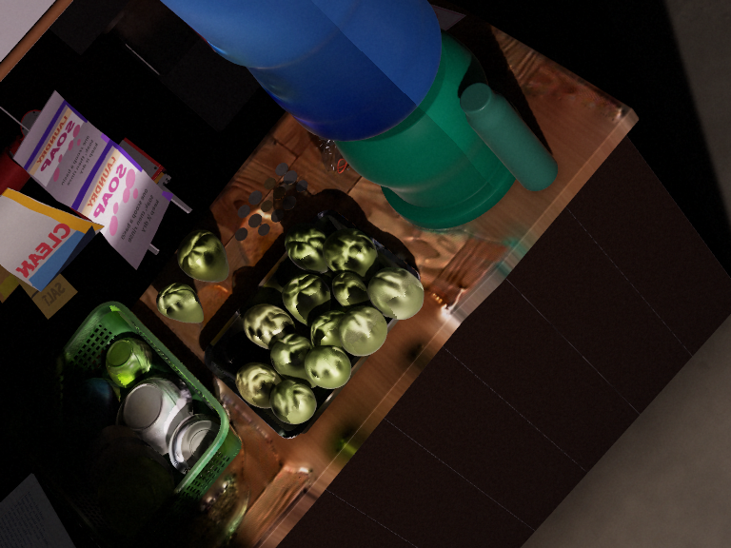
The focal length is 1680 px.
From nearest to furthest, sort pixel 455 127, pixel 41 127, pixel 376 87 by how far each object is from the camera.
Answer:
pixel 41 127 → pixel 376 87 → pixel 455 127

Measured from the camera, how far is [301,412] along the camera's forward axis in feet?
8.420

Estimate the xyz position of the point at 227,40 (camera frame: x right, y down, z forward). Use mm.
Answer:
(-182, -308, 2218)

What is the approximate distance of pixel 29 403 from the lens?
286.7 centimetres

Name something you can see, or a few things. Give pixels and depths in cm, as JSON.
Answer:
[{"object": "teal cylinder", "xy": [508, 138], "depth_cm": 251.1}, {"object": "chayote", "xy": [306, 298], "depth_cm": 263.8}]

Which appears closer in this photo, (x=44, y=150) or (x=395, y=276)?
(x=44, y=150)

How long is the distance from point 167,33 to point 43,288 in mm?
828

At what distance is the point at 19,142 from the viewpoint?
2.852 metres

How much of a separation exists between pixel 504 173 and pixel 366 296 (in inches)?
11.57

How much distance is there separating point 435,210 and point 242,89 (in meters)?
0.657

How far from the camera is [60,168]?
2.251m

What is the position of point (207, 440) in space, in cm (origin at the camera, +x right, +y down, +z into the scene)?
(-25.2, 26.4, 268.0)

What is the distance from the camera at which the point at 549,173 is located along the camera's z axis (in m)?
2.618

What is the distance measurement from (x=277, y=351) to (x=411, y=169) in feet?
1.155

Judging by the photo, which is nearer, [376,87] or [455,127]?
[376,87]

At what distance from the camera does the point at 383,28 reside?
7.597 feet

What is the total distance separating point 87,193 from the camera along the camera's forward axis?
90.57 inches

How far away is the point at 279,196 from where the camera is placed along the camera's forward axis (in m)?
2.892
